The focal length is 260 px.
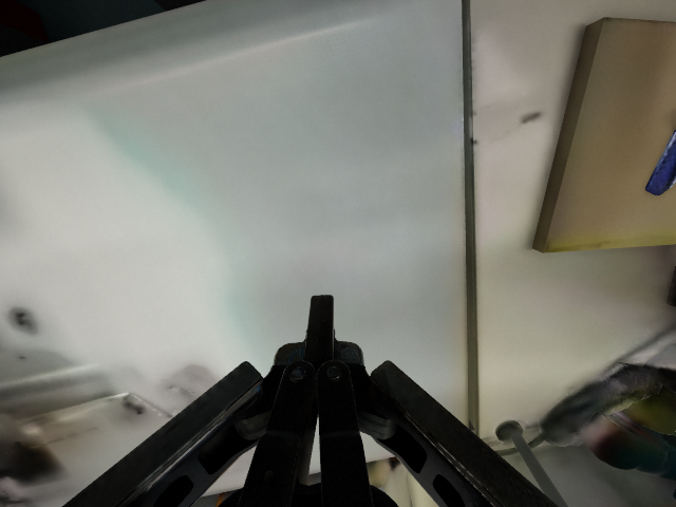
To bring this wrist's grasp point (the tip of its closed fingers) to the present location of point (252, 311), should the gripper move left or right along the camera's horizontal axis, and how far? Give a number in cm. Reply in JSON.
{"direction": "left", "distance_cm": 8.9}

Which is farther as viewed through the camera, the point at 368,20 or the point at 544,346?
the point at 544,346

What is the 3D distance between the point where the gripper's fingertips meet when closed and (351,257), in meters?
0.15

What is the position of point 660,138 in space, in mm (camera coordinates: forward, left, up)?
(247, -302, 107)

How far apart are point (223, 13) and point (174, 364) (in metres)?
0.36

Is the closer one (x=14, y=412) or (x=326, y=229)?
(x=326, y=229)

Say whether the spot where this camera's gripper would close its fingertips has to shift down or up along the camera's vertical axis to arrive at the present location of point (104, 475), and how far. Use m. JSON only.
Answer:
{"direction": "down", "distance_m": 0.028}

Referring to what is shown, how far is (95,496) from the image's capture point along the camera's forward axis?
63mm

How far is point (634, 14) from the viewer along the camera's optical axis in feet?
0.74

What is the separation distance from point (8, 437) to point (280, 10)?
1.942 ft

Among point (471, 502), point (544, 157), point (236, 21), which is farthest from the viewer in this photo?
point (544, 157)

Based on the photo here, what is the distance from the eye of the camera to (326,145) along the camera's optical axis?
0.25m

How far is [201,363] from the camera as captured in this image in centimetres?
32.2

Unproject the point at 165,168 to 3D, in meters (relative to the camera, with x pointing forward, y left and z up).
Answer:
(0.245, 0.160, 0.079)

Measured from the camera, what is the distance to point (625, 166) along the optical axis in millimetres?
254

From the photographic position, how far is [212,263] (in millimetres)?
280

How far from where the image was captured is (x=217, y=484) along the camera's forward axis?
39.9 cm

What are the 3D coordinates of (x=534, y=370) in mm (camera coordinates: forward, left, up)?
(360, -268, -159)

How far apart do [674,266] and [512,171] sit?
0.829 feet

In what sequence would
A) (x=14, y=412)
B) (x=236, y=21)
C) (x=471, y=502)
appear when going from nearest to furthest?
(x=471, y=502), (x=236, y=21), (x=14, y=412)

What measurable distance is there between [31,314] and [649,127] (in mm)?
645

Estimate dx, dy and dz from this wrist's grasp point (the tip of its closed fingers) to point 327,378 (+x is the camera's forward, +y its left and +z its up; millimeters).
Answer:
(-46, -4, -15)

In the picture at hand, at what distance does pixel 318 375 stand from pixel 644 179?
0.37 m

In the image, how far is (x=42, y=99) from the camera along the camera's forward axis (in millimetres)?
221

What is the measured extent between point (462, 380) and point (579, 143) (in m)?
0.30

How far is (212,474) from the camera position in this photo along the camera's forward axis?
0.284 ft

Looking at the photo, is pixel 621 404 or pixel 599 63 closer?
pixel 599 63
